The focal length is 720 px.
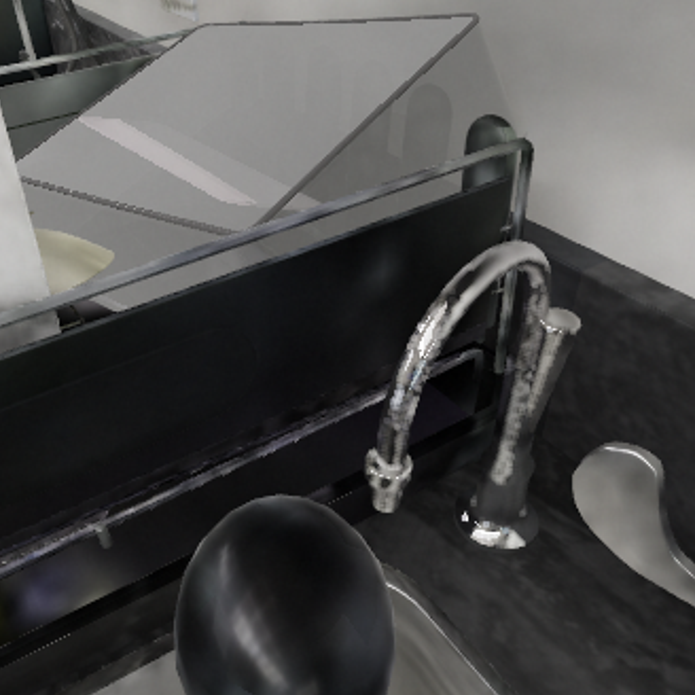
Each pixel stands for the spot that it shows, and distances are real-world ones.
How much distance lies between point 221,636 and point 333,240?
204mm

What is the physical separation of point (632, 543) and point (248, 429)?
138mm

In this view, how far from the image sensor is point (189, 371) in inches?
9.79

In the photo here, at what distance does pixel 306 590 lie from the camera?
6.9 centimetres

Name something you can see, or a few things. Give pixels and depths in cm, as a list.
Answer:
- faucet handle (621, 511): 25.6 cm

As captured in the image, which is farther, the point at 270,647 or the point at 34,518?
the point at 34,518

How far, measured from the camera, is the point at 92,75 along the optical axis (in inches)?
17.23

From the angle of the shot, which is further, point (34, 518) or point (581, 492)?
point (581, 492)

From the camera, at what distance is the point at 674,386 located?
328 millimetres

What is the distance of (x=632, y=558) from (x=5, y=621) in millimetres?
242

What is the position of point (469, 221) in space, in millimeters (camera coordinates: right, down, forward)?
(47, -51, 301)

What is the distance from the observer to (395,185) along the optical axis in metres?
0.264

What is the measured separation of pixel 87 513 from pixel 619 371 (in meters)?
0.240

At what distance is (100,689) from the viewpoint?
0.976 feet

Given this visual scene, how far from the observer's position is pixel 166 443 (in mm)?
260

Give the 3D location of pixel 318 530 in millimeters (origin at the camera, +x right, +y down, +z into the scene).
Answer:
(-3, 19, 75)

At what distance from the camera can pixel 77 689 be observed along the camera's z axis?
28.5 centimetres

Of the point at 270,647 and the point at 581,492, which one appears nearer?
the point at 270,647
